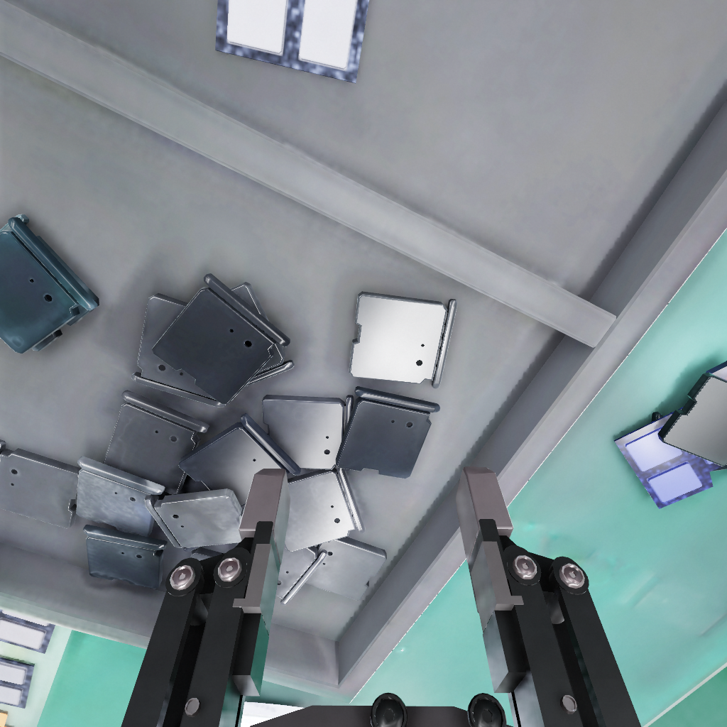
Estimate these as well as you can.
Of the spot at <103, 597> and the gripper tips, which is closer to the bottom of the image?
the spot at <103, 597>
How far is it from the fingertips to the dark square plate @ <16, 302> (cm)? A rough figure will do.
about 16 centimetres
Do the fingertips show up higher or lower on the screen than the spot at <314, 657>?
higher
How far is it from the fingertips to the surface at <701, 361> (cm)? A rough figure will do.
about 18 centimetres
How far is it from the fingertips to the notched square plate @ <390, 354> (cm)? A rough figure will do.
about 7 centimetres
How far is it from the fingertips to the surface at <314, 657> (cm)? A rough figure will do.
about 19 centimetres
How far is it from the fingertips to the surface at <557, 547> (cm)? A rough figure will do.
about 18 centimetres
